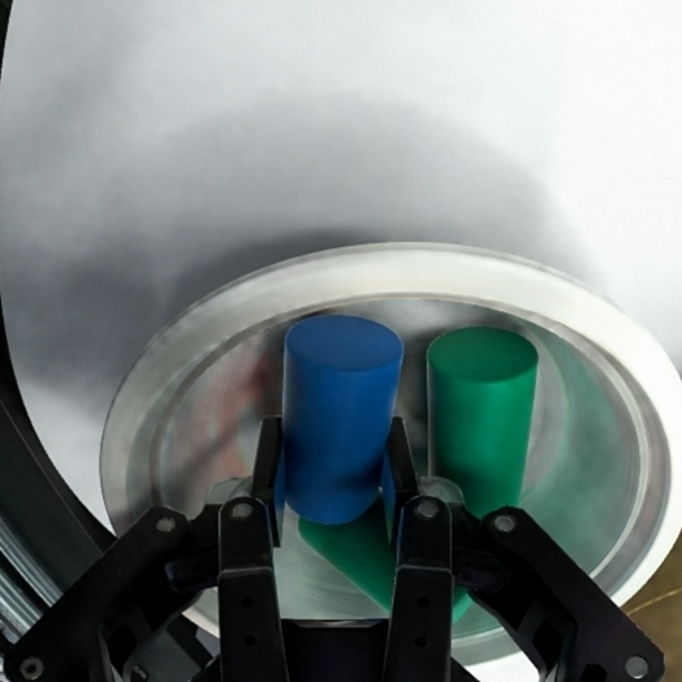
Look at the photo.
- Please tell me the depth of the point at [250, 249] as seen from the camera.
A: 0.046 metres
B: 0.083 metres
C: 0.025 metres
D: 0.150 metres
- D
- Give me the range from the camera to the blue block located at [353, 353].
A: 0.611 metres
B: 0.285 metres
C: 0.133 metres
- C
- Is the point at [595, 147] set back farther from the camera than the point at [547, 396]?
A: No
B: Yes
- A
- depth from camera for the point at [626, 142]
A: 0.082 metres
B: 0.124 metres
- B
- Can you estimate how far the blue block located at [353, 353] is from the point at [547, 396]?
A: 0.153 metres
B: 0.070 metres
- B
